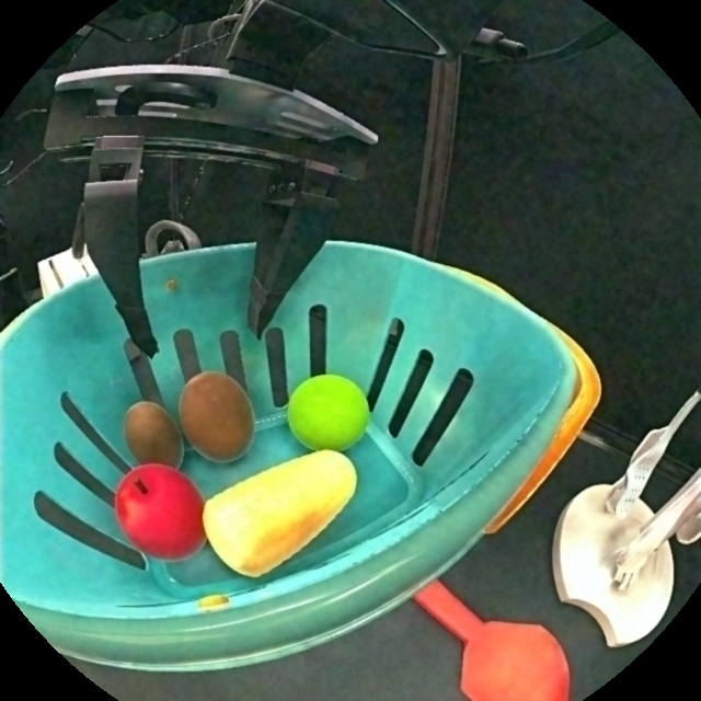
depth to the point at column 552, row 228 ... 19cm.
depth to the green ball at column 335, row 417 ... 17cm.
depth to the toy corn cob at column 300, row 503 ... 11cm.
